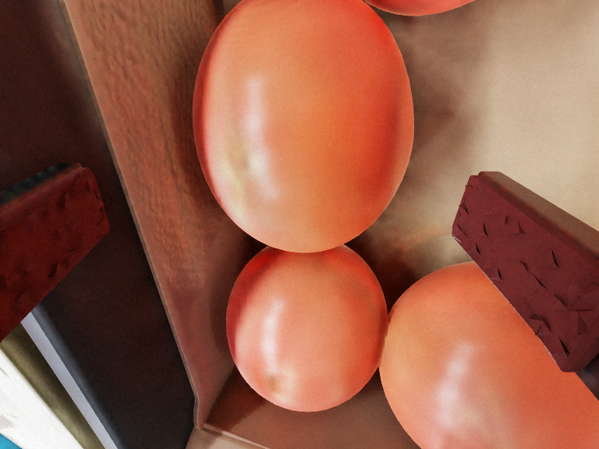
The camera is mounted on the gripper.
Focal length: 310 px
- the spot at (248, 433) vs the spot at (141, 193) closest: spot at (141, 193)
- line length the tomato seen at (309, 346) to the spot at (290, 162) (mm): 80
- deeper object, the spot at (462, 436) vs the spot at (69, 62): spot at (462, 436)
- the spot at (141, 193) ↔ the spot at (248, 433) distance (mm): 140
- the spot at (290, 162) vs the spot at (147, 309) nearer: spot at (290, 162)
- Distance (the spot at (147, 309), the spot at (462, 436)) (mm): 130
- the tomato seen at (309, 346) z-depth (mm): 129
